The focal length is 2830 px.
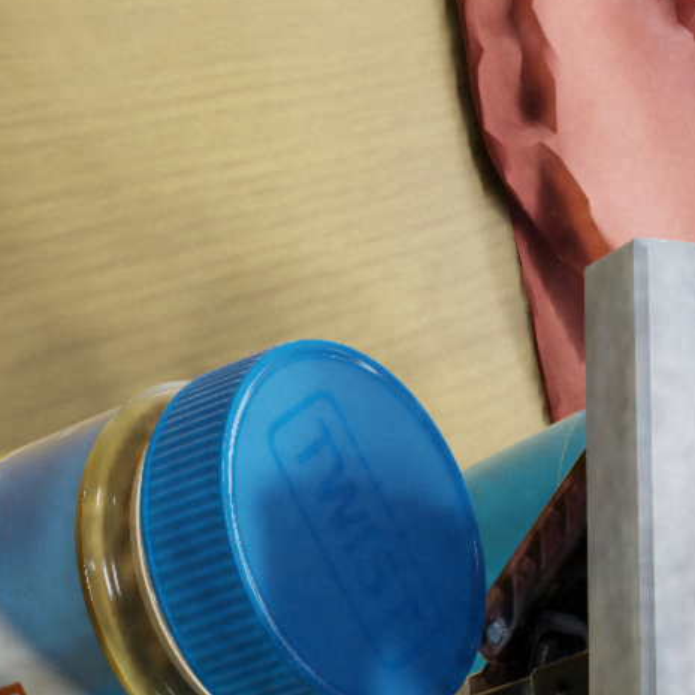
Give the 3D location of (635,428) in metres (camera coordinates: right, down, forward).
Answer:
(0.043, 0.012, 0.422)

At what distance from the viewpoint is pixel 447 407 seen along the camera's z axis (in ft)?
2.505

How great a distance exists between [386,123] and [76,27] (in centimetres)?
11.9

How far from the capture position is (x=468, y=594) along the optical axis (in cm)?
52.2

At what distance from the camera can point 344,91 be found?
0.773m

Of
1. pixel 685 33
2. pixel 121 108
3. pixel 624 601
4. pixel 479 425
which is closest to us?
pixel 624 601

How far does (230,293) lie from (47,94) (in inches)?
2.76

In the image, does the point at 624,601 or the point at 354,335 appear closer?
the point at 624,601

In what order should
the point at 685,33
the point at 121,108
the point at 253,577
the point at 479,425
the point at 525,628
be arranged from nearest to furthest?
the point at 253,577 → the point at 525,628 → the point at 121,108 → the point at 479,425 → the point at 685,33

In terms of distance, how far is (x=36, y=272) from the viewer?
0.656 metres

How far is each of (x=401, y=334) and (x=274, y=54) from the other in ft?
0.269

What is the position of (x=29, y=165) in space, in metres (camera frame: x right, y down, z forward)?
(-0.075, -0.043, 0.666)

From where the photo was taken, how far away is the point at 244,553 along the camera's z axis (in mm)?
477

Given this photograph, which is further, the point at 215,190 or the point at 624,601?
the point at 215,190

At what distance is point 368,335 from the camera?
746 mm

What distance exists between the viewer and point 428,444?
1.727 ft

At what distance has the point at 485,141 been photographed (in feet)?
2.648

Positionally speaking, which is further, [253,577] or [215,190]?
[215,190]

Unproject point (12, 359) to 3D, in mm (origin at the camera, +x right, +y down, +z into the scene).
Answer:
(-76, 3, 641)

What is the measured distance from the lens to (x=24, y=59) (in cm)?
67.6

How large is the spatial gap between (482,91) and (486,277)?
0.055 m

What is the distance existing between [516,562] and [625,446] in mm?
141

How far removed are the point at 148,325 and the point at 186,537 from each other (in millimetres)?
204
